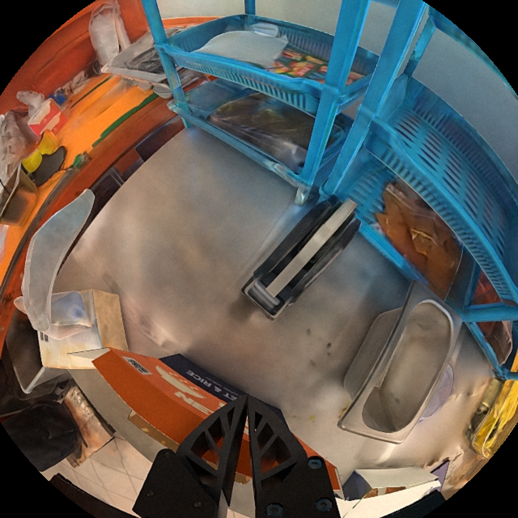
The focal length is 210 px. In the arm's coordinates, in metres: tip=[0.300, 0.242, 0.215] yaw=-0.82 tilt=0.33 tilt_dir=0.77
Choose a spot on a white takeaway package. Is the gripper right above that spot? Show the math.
White takeaway package: pixel (91, 319)
Going straight down, the gripper lands at: (254, 356)
Error right in the picture ≈ -0.210 m
Error up in the picture ≈ 0.037 m
Picture right, in the arm's axes = (cos(yaw), sin(yaw)) = (cos(-0.82), sin(-0.82)) = (0.682, -0.731)
Picture up, in the arm's axes = (-sin(yaw), cos(yaw)) = (0.731, 0.682)
Move = error right × picture right + error up × picture up = -0.210 × (0.682, -0.731) + 0.037 × (0.731, 0.682) = (-0.116, 0.179) m
Goal = tip + move = (0.300, 0.242) + (-0.116, 0.179) = (0.184, 0.421) m
Length of the move = √((-0.116)² + 0.179²) = 0.213 m
Lined up (within 0.02 m)? 0.213 ≥ 0.02, so no
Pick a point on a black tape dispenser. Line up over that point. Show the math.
Black tape dispenser: pixel (284, 284)
Going straight down, the gripper lands at: (254, 356)
Error right in the picture ≈ 0.030 m
Error up in the picture ≈ 0.088 m
Picture right, in the arm's axes = (cos(yaw), sin(yaw)) = (cos(-0.82), sin(-0.82)) = (0.682, -0.731)
Picture up, in the arm's axes = (-sin(yaw), cos(yaw)) = (0.731, 0.682)
Move = error right × picture right + error up × picture up = 0.030 × (0.682, -0.731) + 0.088 × (0.731, 0.682) = (0.085, 0.038) m
Goal = tip + move = (0.300, 0.242) + (0.085, 0.038) = (0.385, 0.280) m
Length of the move = √(0.085² + 0.038²) = 0.093 m
Already lined up (within 0.02 m)? 0.093 ≥ 0.02, so no
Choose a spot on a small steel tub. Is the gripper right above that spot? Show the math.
Small steel tub: pixel (389, 390)
Going straight down, the gripper lands at: (254, 356)
Error right in the picture ≈ 0.188 m
Error up in the picture ≈ -0.063 m
Picture right, in the arm's axes = (cos(yaw), sin(yaw)) = (cos(-0.82), sin(-0.82)) = (0.682, -0.731)
Picture up, in the arm's axes = (-sin(yaw), cos(yaw)) = (0.731, 0.682)
Move = error right × picture right + error up × picture up = 0.188 × (0.682, -0.731) + (-0.063) × (0.731, 0.682) = (0.082, -0.180) m
Goal = tip + move = (0.300, 0.242) + (0.082, -0.180) = (0.382, 0.062) m
Length of the move = √(0.082² + (-0.180)²) = 0.198 m
Lined up (within 0.02 m)? 0.198 ≥ 0.02, so no
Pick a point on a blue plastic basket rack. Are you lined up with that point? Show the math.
Blue plastic basket rack: pixel (244, 65)
Going straight down, the gripper lands at: (254, 356)
Error right in the picture ≈ -0.009 m
Error up in the picture ≈ 0.291 m
Picture right, in the arm's axes = (cos(yaw), sin(yaw)) = (cos(-0.82), sin(-0.82)) = (0.682, -0.731)
Picture up, in the arm's axes = (-sin(yaw), cos(yaw)) = (0.731, 0.682)
Move = error right × picture right + error up × picture up = -0.009 × (0.682, -0.731) + 0.291 × (0.731, 0.682) = (0.207, 0.205) m
Goal = tip + move = (0.300, 0.242) + (0.207, 0.205) = (0.507, 0.447) m
Length of the move = √(0.207² + 0.205²) = 0.291 m
Lined up (within 0.02 m)? 0.291 ≥ 0.02, so no
